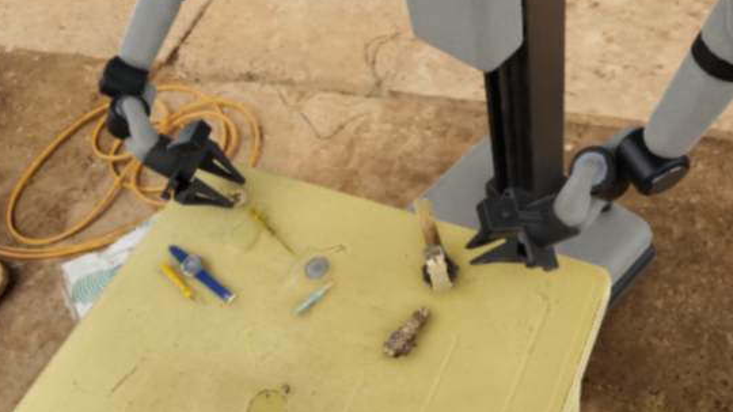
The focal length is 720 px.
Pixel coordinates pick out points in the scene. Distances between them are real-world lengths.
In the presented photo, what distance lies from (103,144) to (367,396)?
1698mm

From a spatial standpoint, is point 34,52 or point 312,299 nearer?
point 312,299

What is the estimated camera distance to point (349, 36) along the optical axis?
7.561ft

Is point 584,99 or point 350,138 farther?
point 350,138

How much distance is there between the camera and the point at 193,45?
244.1 centimetres

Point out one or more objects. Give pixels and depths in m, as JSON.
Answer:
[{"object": "blue strap watch", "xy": [197, 264], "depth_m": 1.056}, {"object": "brown watch", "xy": [398, 343], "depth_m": 0.910}]

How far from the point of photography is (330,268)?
101.2 cm

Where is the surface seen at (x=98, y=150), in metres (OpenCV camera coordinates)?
(-0.851, -0.177, 2.294)

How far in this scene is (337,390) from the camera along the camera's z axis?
35.59 inches

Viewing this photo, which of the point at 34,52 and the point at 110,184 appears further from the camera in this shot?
the point at 34,52

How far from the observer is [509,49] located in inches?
41.51

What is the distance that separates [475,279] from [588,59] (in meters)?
1.293

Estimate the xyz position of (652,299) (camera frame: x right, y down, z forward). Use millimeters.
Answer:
(645, 211, 1614)

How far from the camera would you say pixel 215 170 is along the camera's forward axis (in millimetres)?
1131

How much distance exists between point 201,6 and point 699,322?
196.8cm

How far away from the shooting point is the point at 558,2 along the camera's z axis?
1146 millimetres

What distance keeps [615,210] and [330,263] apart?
31.68 inches

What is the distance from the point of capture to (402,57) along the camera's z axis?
2.199 m
